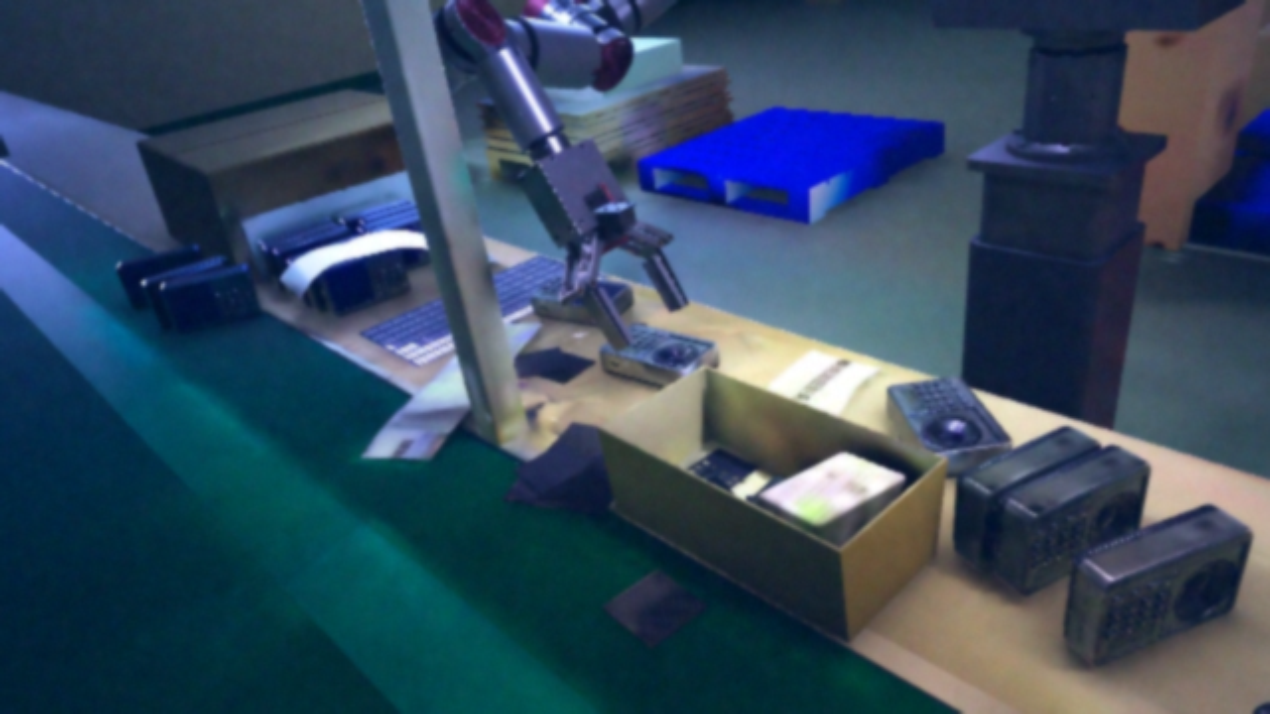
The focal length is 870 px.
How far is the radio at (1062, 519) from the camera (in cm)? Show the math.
Real size ≈ 12.0 cm
Endpoints: (992, 557), (1150, 473)
Size in the image = √((1150 − 992)² + (557 − 473)²) = 179 px
Depth = focal length × real size / size in the image = 870 × 12.0 / 179 = 58.3 cm
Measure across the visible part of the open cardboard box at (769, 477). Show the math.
Real size ≈ 24.9 cm
Endpoints: (637, 402), (924, 565)
Size in the image = √((924 − 637)² + (565 − 402)²) = 330 px
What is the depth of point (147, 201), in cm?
181.7
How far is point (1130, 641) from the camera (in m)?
0.527
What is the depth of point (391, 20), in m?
0.643
